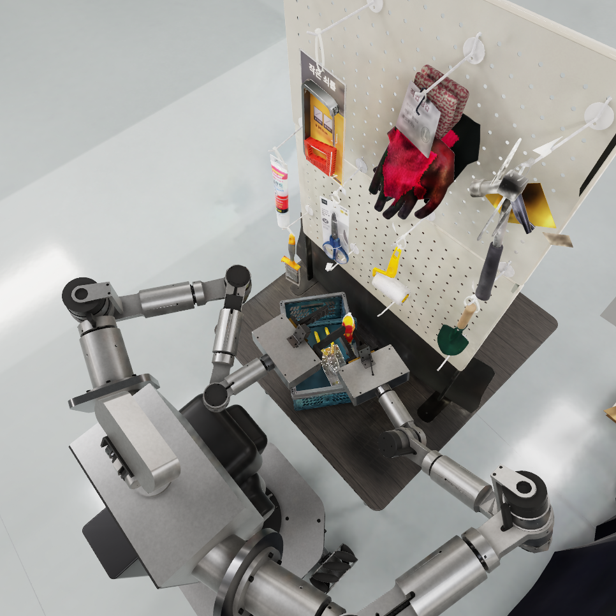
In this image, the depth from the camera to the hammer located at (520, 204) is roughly 57.2 cm.
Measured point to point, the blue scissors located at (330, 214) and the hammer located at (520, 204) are 47.4 cm apart.
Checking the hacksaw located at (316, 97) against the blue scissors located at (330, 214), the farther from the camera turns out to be the blue scissors.
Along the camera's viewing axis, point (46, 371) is 225.0 cm out.
